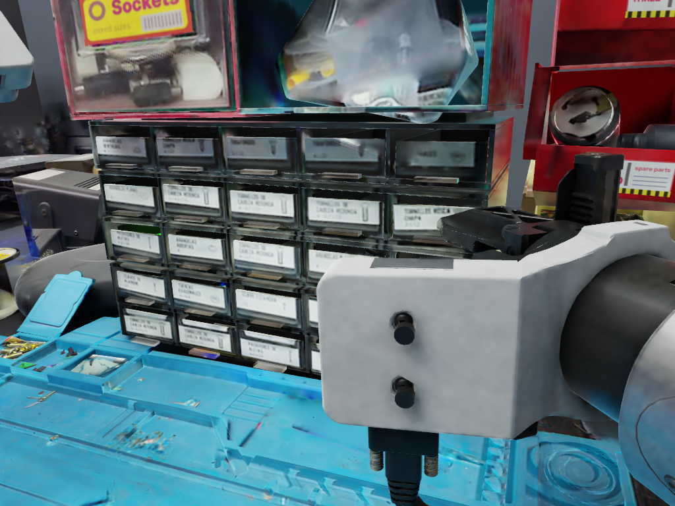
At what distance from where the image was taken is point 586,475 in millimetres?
244

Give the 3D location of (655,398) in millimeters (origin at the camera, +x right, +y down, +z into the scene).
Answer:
(69, 31, 109)

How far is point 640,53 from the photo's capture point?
307 millimetres

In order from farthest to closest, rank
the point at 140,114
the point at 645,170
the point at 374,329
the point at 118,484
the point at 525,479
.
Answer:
1. the point at 645,170
2. the point at 140,114
3. the point at 118,484
4. the point at 525,479
5. the point at 374,329

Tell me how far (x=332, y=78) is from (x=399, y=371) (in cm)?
17.3

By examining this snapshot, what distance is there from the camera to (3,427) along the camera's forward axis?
0.300m

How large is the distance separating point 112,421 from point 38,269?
0.244 meters

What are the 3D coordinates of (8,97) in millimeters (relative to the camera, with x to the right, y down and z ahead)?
(-165, -78, 252)

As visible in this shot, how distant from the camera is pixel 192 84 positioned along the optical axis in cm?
27.0

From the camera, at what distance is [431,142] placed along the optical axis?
0.848 feet

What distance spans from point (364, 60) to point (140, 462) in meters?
0.239

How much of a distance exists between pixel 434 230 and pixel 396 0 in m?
0.116

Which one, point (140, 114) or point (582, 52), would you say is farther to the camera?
point (582, 52)

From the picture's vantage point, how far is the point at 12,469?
0.874 ft

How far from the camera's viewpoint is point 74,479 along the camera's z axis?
0.257 metres

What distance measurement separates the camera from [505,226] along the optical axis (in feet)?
0.607

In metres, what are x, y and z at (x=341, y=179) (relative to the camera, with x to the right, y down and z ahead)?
(0.002, -0.041, 0.281)

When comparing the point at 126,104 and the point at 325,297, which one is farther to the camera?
the point at 126,104

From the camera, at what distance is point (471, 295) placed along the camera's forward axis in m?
0.132

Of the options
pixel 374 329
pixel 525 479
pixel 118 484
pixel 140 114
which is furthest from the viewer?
pixel 140 114

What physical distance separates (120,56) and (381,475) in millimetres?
269

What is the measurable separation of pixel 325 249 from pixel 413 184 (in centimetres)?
8.2

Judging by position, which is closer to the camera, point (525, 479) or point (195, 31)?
point (525, 479)
